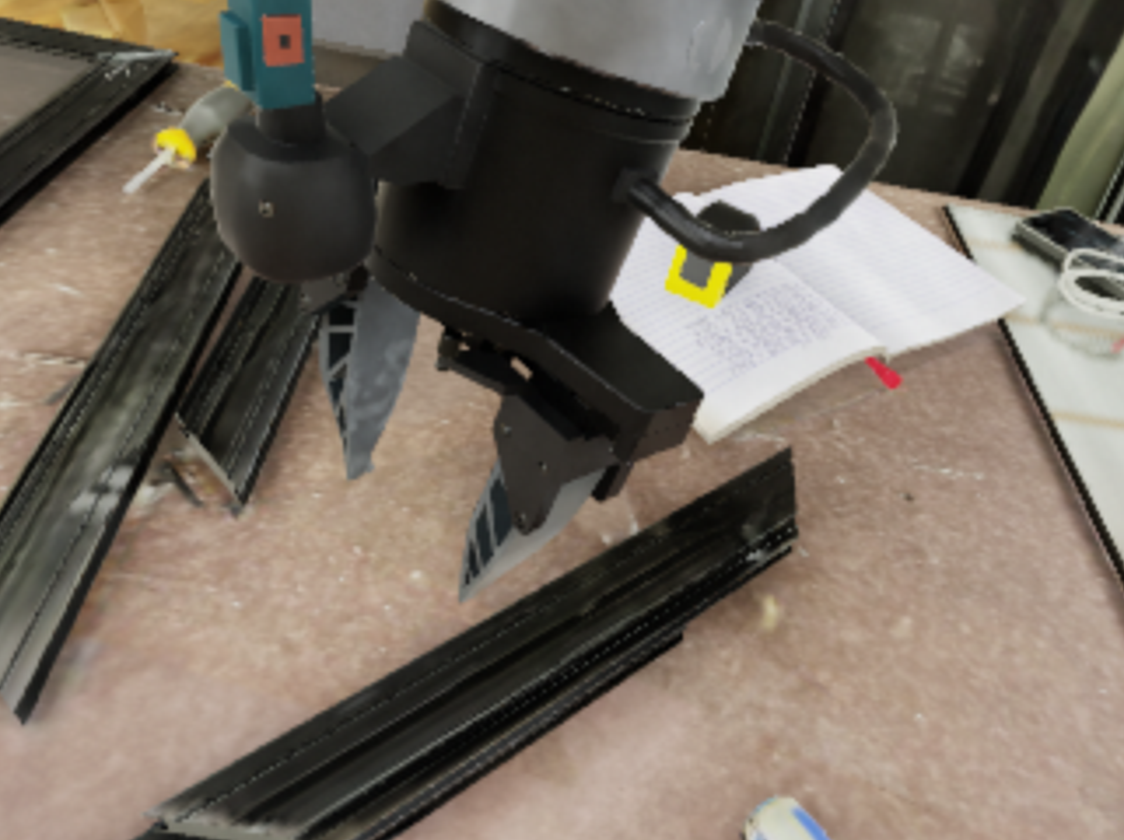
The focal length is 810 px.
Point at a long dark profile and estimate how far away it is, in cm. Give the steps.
Position in the image: (68, 495)
Edge pixels: (52, 419), (150, 466)
Size in the image = sqrt((150 - 52)^2 + (466 - 419)^2) = 109 px
Physical size: about 4.8 cm
Depth = focal length * physical size / size in the image = 810 * 4.8 / 109 = 35.7 cm
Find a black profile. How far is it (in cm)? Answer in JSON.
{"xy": [719, 547], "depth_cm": 37.0}
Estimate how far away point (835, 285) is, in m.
0.570
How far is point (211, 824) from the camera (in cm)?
25.6
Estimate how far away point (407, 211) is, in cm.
19.1
